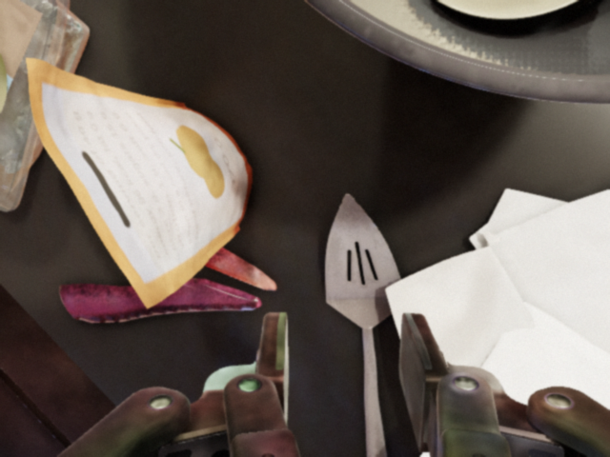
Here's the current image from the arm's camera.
how far the clear plastic food container at column 67, row 51 from gripper fingers
[inches]

15.7 inches

to reach the white snack pouch at column 185, row 185 do the jaws go right? Answer yes or no.

no

distance left right from fingers to the metal cake server at column 350, row 219? [inches]

right 0.8 inches

In the end effector's frame, what displacement reaches the spot at pixel column 234, row 56? [inches]

left 2.6 inches, up 2.9 inches and forward 12.9 inches

Determine the axial distance between the fingertips and the metal cake server at column 350, row 219. [inches]

10.0 inches

can u tell if the spot at pixel column 457, row 309 is left or right of gripper

right

What's the approach distance from the fingertips to the white snack pouch at column 185, row 185? [inches]

8.7 inches

